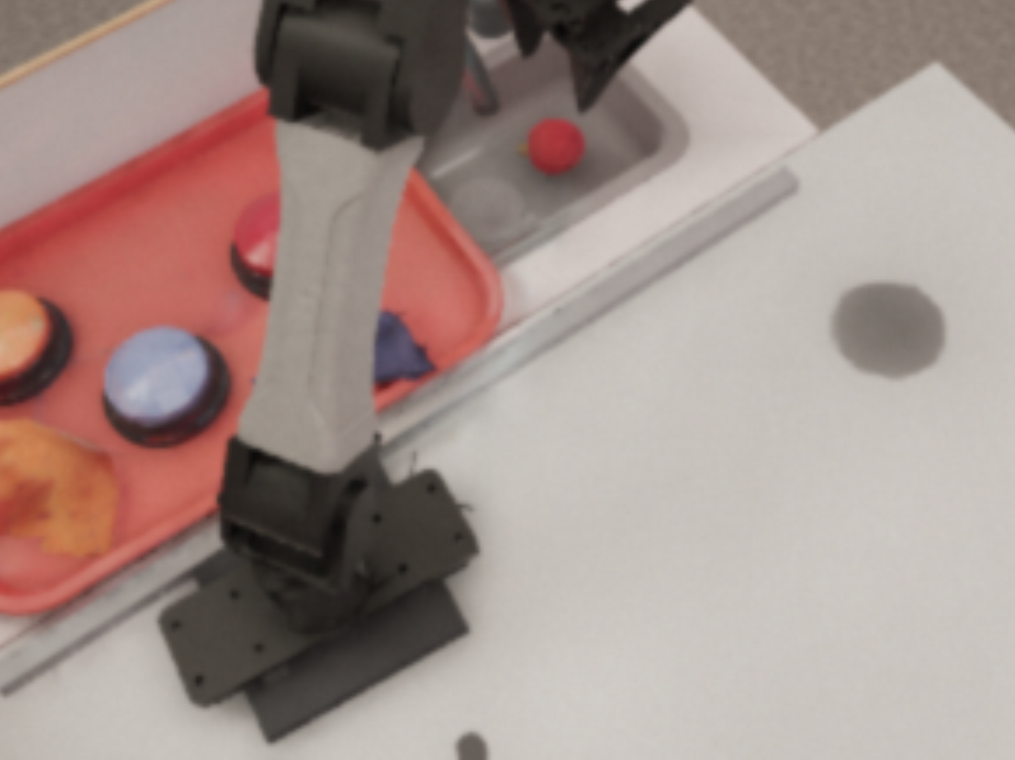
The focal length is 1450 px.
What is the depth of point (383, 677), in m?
0.909
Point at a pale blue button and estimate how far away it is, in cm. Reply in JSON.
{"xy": [169, 383], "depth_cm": 98.8}
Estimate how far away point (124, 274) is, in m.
1.081
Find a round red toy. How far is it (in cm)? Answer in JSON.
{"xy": [568, 145], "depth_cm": 116.4}
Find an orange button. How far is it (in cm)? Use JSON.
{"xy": [15, 365], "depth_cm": 100.7}
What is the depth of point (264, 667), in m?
0.895
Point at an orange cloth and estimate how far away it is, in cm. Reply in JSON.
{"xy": [1, 481], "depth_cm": 97.5}
